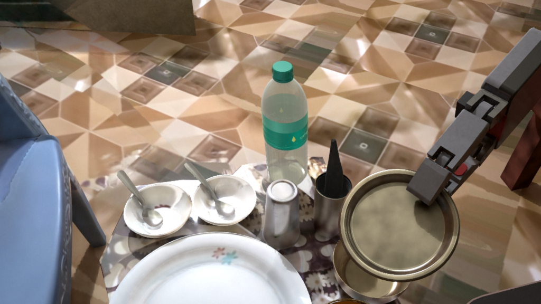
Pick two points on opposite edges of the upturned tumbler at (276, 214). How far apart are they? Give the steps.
Actual span ≈ 5.5 cm
Edges: (264, 214), (298, 214)
Span in the image = 298 - 264 = 34 px
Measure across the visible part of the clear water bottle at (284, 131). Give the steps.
Actual span ≈ 7.7 cm
Edges: (263, 131), (307, 131)
Span in the image = 307 - 263 = 44 px
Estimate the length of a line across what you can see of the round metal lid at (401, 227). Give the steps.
Actual span ≈ 14.9 cm
Edges: (347, 195), (450, 257)
Span in the image = √((450 - 347)² + (257 - 195)²) = 120 px
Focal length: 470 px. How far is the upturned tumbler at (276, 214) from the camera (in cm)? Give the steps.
Depth = focal length · actual span / span in the image = 470 · 5.5 / 34 = 76.0 cm
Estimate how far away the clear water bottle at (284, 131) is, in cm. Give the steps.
Depth = focal length · actual span / span in the image = 470 · 7.7 / 44 = 82.2 cm
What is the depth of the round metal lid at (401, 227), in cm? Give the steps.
Depth = focal length · actual span / span in the image = 470 · 14.9 / 120 = 58.4 cm
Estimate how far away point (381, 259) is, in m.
0.594
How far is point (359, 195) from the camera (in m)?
0.637
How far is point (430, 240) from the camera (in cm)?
58.7
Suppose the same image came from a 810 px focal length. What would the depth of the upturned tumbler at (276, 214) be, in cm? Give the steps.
Depth = focal length · actual span / span in the image = 810 · 5.5 / 34 = 131.0 cm
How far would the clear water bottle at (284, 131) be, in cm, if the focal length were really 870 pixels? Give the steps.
Depth = focal length · actual span / span in the image = 870 · 7.7 / 44 = 152.2 cm
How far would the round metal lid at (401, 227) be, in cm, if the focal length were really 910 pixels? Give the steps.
Depth = focal length · actual span / span in the image = 910 · 14.9 / 120 = 113.0 cm
